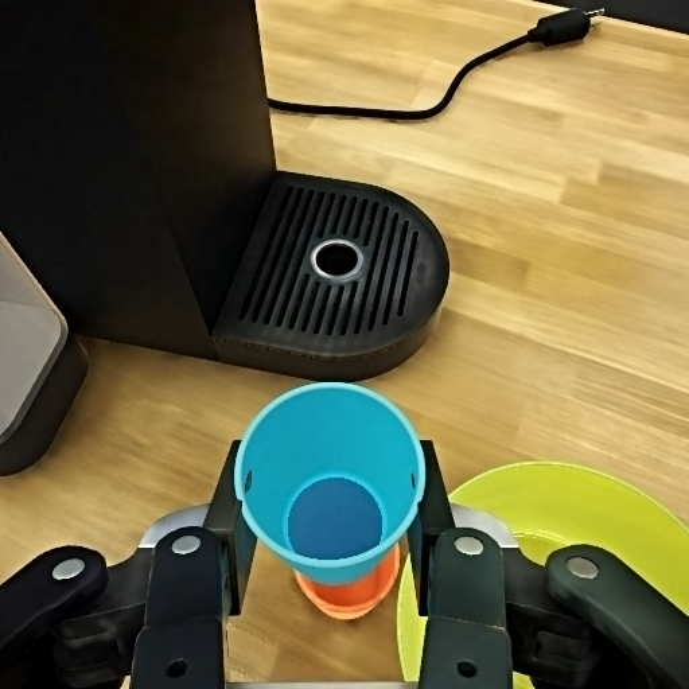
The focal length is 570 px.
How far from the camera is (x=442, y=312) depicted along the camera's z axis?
31.8 centimetres

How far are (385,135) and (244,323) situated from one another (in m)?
0.198

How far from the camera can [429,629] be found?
3.16 inches

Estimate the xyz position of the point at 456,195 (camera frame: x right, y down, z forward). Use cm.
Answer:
(7.3, -9.6, 36.7)

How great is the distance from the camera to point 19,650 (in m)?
0.085

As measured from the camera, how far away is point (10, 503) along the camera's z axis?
262 millimetres

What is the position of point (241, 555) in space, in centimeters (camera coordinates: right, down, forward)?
(-2.2, 4.4, 11.9)

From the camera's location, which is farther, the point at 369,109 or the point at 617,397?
the point at 369,109

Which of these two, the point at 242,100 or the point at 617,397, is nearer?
the point at 242,100

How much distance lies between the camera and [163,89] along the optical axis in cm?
18.9

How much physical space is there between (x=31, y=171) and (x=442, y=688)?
208 mm

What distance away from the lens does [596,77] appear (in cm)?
43.4

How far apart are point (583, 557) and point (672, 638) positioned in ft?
0.060

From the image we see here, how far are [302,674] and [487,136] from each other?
34.7 centimetres

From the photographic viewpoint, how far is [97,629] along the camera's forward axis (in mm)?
96

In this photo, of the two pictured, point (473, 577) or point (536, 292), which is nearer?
point (473, 577)

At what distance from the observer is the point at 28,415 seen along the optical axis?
0.253 meters
